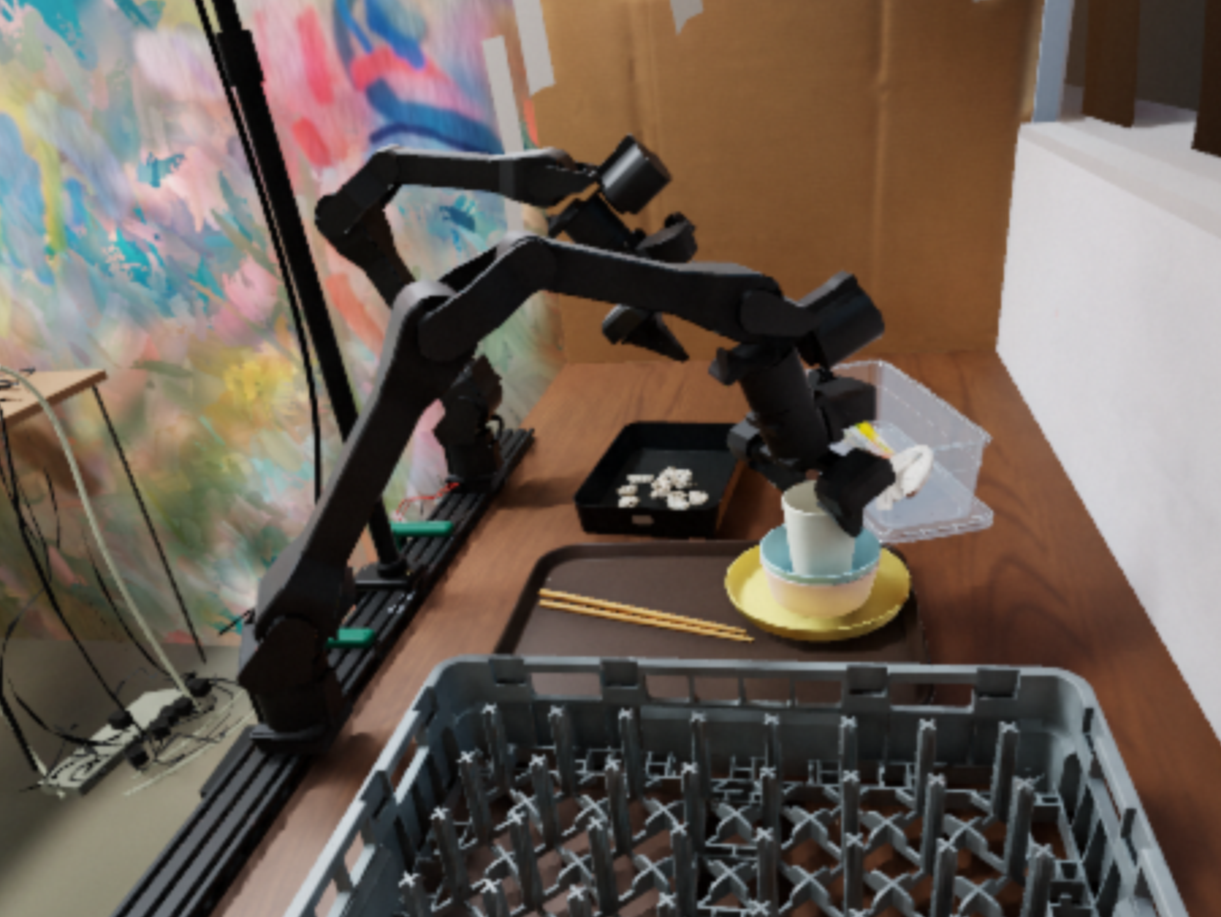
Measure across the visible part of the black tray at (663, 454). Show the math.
Physical span ≈ 19.6 cm
Edge pixels: (589, 475), (737, 482)
Apparent span = √((737 − 589)² + (482 − 475)²) = 148 px
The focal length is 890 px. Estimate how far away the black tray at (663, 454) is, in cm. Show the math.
Distance from the camera = focal length × physical span / apparent span = 890 × 19.6 / 148 = 117.9 cm
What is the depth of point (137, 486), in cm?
216.4
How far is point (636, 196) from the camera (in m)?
0.985
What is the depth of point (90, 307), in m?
1.944
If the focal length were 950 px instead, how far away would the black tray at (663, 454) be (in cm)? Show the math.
Distance from the camera = focal length × physical span / apparent span = 950 × 19.6 / 148 = 125.8 cm
